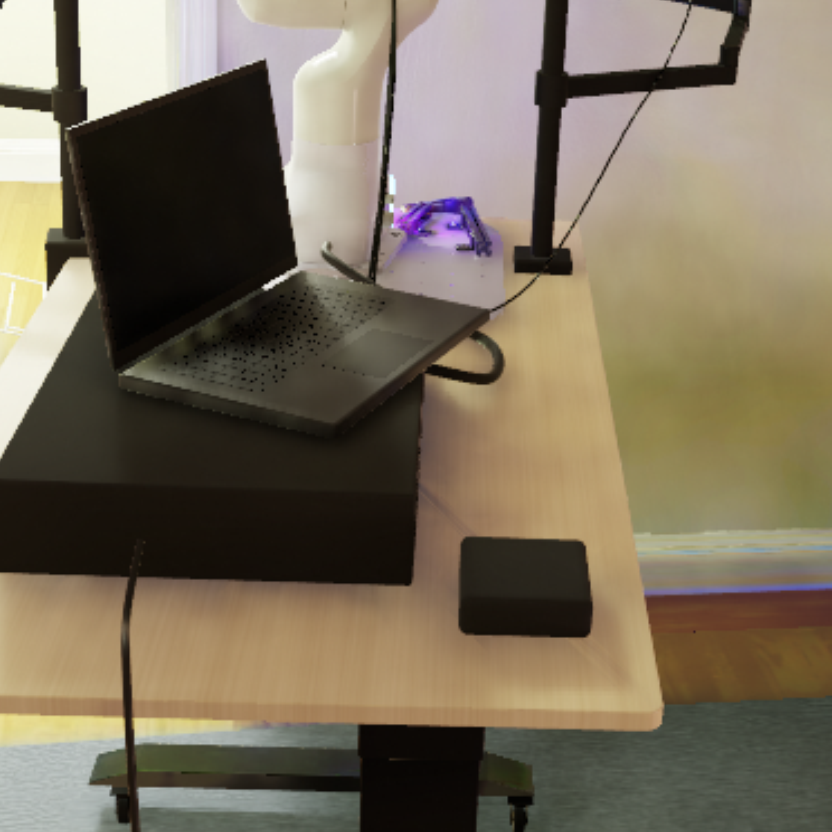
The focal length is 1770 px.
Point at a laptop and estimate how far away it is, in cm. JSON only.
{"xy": [184, 162], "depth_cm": 173.0}
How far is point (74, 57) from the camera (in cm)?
213.9
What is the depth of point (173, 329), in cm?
172.3
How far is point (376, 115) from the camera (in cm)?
225.7
